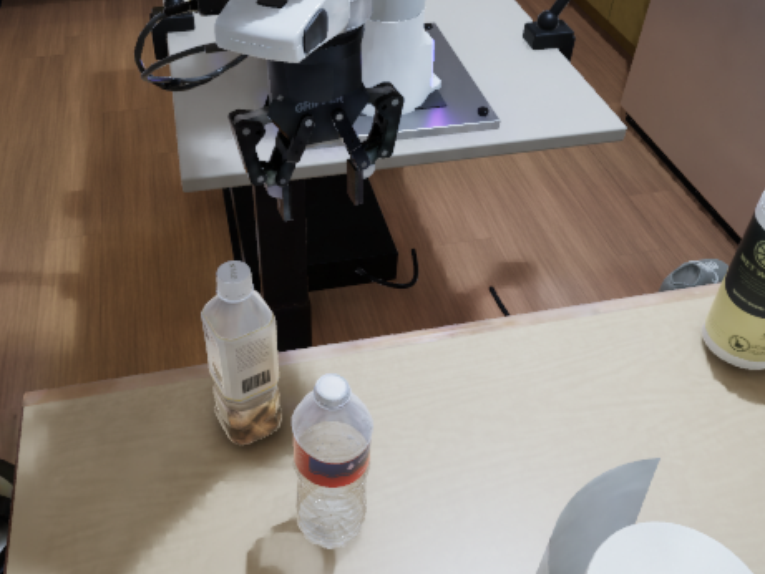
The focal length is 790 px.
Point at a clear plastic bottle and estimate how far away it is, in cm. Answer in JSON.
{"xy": [327, 505], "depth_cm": 67.0}
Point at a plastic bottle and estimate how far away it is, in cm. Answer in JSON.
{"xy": [236, 345], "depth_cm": 70.1}
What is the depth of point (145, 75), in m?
0.61
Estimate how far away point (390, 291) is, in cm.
203.3
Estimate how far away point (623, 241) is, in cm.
218.1
